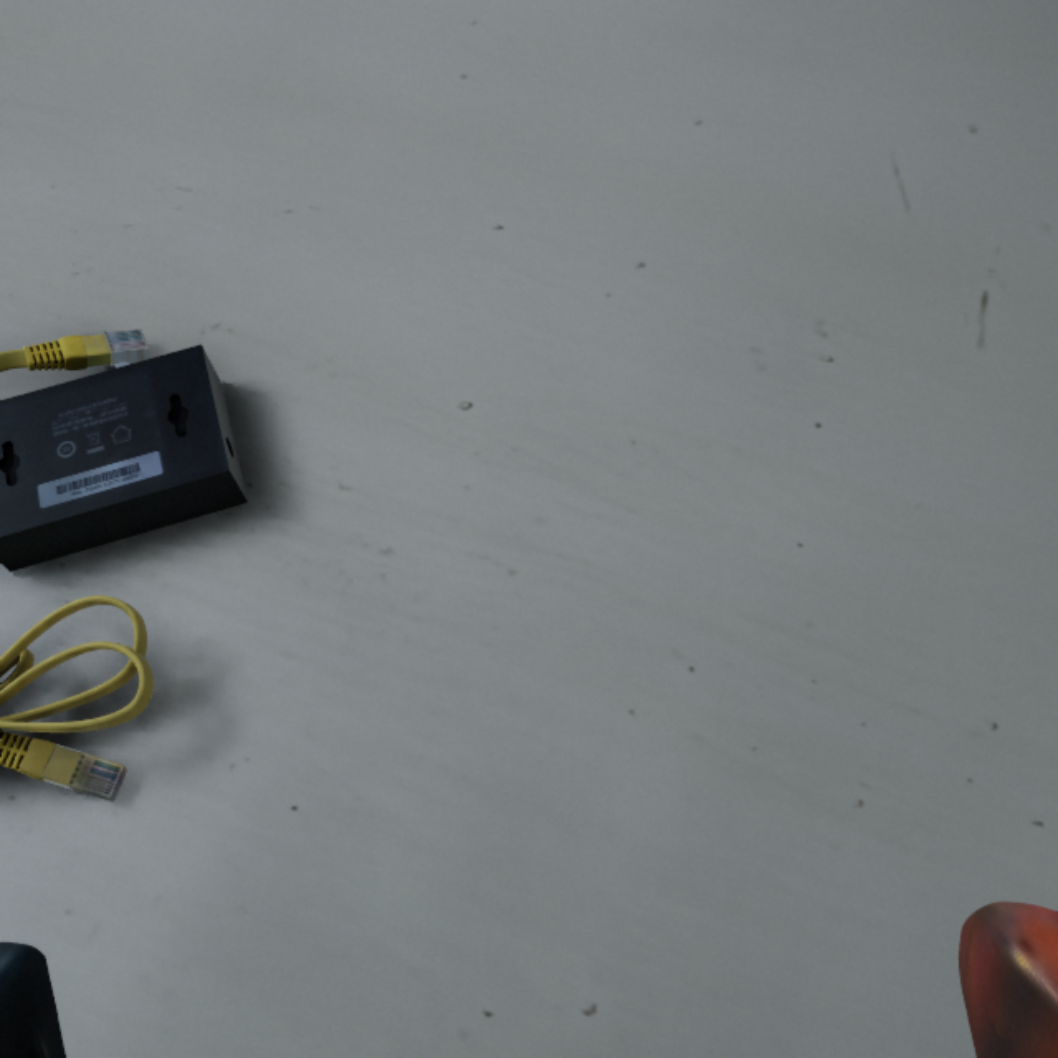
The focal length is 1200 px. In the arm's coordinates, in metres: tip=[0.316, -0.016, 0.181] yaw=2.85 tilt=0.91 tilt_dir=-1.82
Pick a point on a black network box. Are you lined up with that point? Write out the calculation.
Black network box: at (161, 422)
Spot straight below the gripper: below the picture
Gap right in the picture ≈ -0.133 m
Gap up in the picture ≈ 0.195 m
Picture right, in the arm's axes = (cos(yaw), sin(yaw)) = (cos(2.85), sin(2.85)) = (-0.958, 0.287)
Picture up, in the arm's axes = (-sin(yaw), cos(yaw)) = (-0.287, -0.958)
Move = gap right · picture right + gap up · picture up = -0.133 · (-0.958, 0.287) + 0.195 · (-0.287, -0.958) = (0.071, -0.225) m
Target = tip + move = (0.316, -0.016) + (0.071, -0.225) = (0.387, -0.241) m
Length of the move = √(0.071² + (-0.225)²) = 0.236 m
Lined up (within 0.02 m)? 0.236 ≥ 0.02, so no
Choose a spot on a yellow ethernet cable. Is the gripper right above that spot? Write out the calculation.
Yellow ethernet cable: at (113, 719)
Spot straight below the gripper: below the picture
Gap right in the picture ≈ -0.133 m
Gap up in the picture ≈ 0.093 m
Picture right, in the arm's axes = (cos(yaw), sin(yaw)) = (cos(2.85), sin(2.85)) = (-0.958, 0.287)
Picture up, in the arm's axes = (-sin(yaw), cos(yaw)) = (-0.287, -0.958)
Move = gap right · picture right + gap up · picture up = -0.133 · (-0.958, 0.287) + 0.093 · (-0.287, -0.958) = (0.101, -0.127) m
Target = tip + move = (0.316, -0.016) + (0.101, -0.127) = (0.417, -0.143) m
Length of the move = √(0.101² + (-0.127)²) = 0.162 m
Lined up (within 0.02 m)? 0.162 ≥ 0.02, so no
